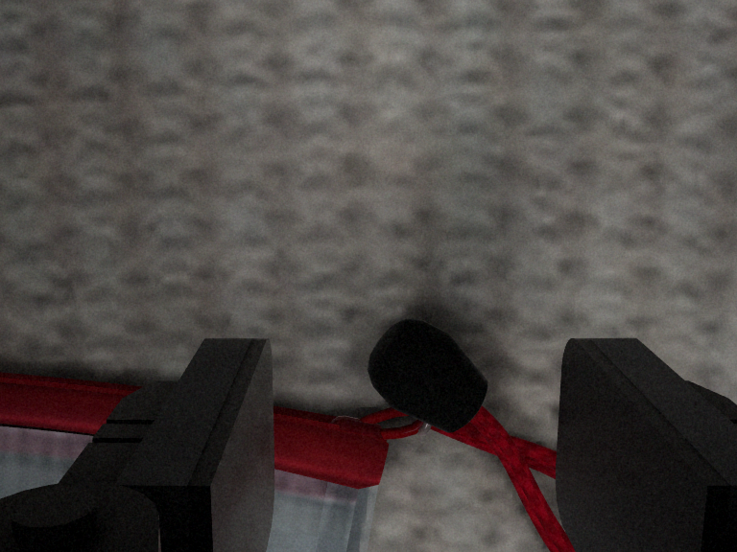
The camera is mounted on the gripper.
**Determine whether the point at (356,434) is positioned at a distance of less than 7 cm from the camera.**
No.

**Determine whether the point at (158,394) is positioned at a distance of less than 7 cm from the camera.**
No.

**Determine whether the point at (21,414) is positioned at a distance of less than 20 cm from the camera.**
Yes.

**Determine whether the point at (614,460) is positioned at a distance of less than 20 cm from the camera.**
Yes.

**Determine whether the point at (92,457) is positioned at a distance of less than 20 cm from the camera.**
Yes.

